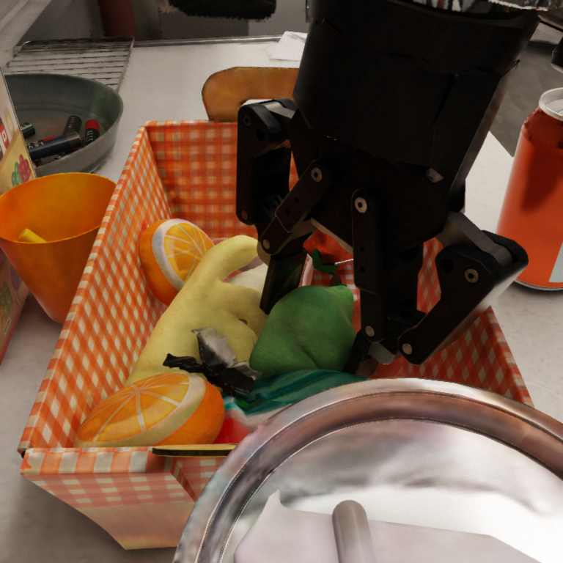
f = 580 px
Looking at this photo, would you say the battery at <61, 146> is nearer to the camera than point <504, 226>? no
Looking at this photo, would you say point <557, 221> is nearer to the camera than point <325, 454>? no
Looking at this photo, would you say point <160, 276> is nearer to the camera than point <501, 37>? no
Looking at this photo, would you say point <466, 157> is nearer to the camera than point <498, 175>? yes
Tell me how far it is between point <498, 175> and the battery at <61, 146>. ~39.9 cm
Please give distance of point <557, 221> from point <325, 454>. ~29.8 cm
